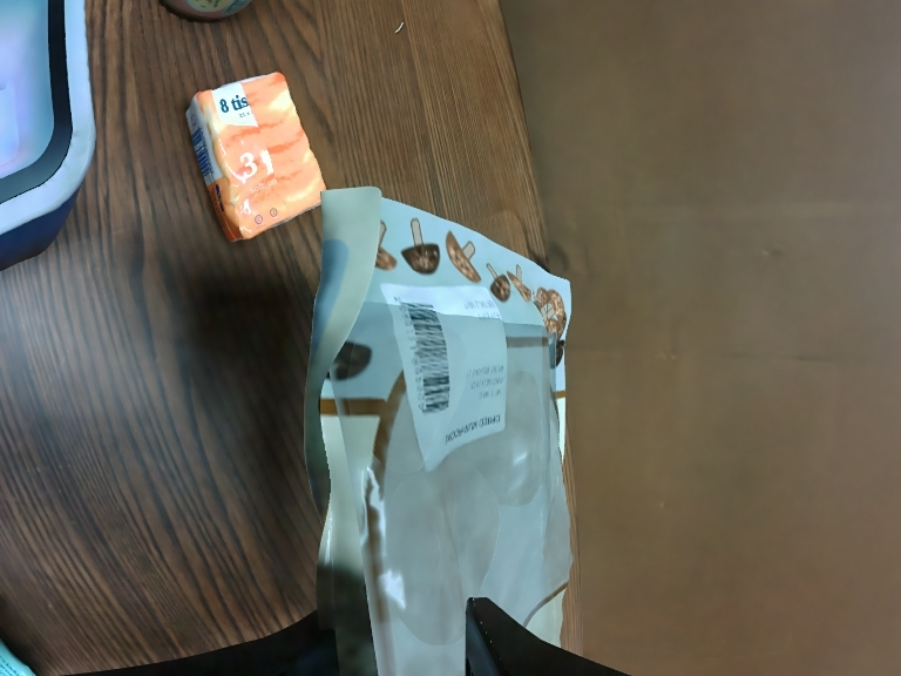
How far must the arm move sideways so the gripper is aligned with the orange tissue pack at (248, 141)? A rough figure will do. Maybe 8 centimeters to the left.
How far is it, along the gripper's heading, from the fingertips to the orange tissue pack at (248, 141)? A rough figure will do. Looks like 9 centimeters.
Please tell me if, in the camera image, the end effector must shift up or down to be aimed at the orange tissue pack at (248, 141). The answer is up.
